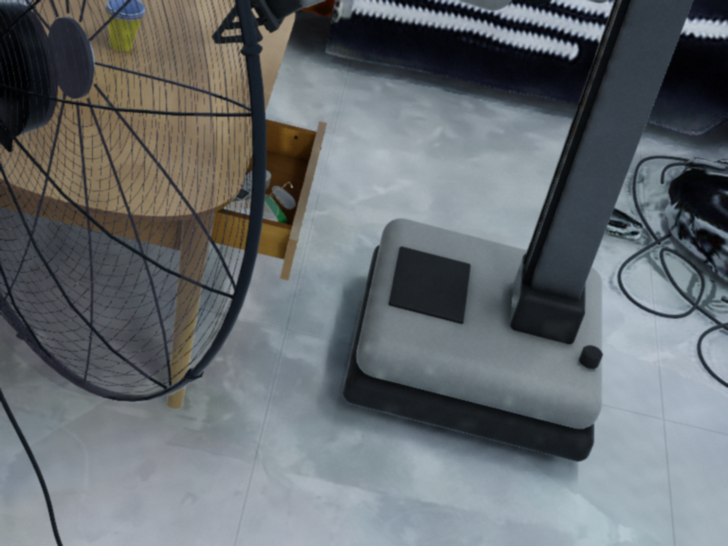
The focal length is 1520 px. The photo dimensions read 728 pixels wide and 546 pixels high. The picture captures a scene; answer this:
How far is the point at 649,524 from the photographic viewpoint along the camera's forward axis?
287.2 centimetres

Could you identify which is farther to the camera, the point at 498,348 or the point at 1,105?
the point at 498,348

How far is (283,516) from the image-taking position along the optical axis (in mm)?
2684

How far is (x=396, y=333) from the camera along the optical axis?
112.41 inches

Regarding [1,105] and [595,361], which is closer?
[1,105]

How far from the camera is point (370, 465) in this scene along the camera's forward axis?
2834mm

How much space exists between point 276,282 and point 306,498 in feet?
2.055

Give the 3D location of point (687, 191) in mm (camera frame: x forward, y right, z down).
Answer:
(3675, 784, -196)

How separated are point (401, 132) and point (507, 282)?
2.868 ft

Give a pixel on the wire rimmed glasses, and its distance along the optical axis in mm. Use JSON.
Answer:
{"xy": [287, 203], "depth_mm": 2844}

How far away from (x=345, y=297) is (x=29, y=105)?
5.678ft

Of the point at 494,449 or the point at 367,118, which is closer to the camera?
the point at 494,449

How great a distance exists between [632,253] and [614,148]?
93.4 centimetres

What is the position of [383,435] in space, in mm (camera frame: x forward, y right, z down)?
(2909, 37, 312)

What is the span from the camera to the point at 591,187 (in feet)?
9.081

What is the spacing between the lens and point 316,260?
3.315 metres

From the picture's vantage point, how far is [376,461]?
112.13 inches

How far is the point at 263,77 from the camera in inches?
117.94
